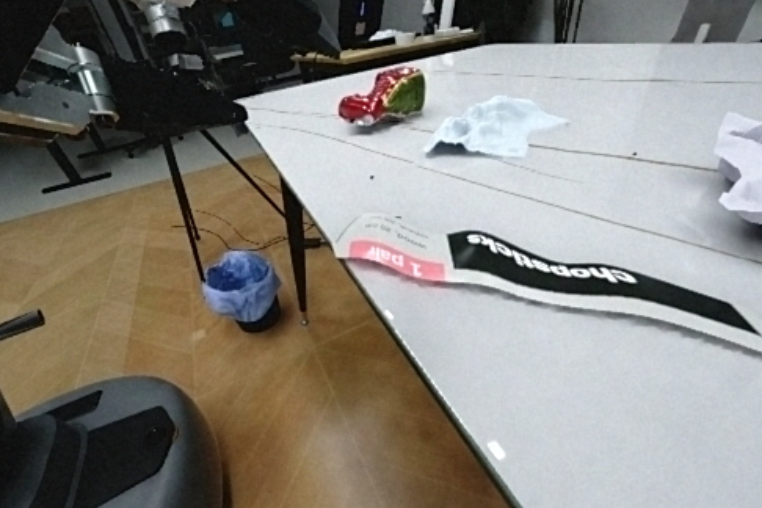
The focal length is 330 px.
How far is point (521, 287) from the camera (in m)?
0.157
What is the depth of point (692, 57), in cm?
50.5
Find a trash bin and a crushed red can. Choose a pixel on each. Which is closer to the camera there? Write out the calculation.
Trash bin: pixel (231, 286), depth ≈ 125.0 cm
Crushed red can: pixel (397, 83), depth ≈ 41.4 cm
Depths: 41.4 < 125.0
Closer: crushed red can
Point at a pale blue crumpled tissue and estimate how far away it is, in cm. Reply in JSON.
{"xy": [493, 118], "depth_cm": 34.0}
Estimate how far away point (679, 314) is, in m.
0.132
